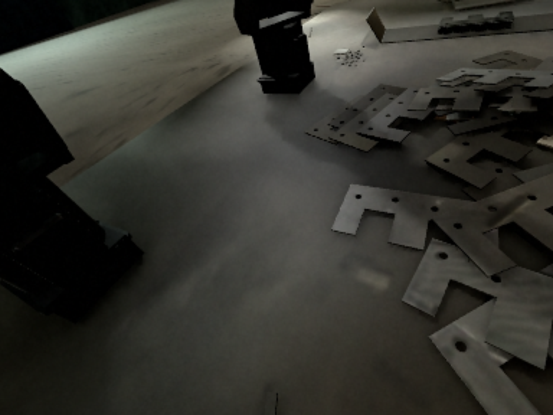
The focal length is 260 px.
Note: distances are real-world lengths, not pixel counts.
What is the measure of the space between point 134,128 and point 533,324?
19.81 inches

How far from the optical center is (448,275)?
0.139 metres

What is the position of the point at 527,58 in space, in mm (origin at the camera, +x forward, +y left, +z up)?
(268, -288, 170)

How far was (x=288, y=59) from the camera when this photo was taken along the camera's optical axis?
0.355 meters

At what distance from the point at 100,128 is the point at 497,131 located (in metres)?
0.550

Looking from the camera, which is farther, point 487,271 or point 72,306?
point 72,306

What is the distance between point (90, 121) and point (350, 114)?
1.543 ft

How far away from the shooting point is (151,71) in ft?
2.277

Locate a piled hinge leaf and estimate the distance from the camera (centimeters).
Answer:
(529, 316), 11.3 centimeters

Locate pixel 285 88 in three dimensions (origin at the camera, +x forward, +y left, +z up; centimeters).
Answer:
(37.7, -1.8, 16.9)

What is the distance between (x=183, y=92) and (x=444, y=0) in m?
0.608

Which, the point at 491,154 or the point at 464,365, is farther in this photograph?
the point at 491,154

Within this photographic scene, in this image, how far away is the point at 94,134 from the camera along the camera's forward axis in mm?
463

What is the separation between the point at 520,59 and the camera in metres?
0.270

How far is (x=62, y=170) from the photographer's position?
39.1 cm

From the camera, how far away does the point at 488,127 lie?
20.4cm

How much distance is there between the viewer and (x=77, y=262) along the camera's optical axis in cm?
18.0

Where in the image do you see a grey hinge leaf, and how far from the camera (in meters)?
(549, 237), 0.133 meters

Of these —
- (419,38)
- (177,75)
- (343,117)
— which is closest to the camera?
(343,117)
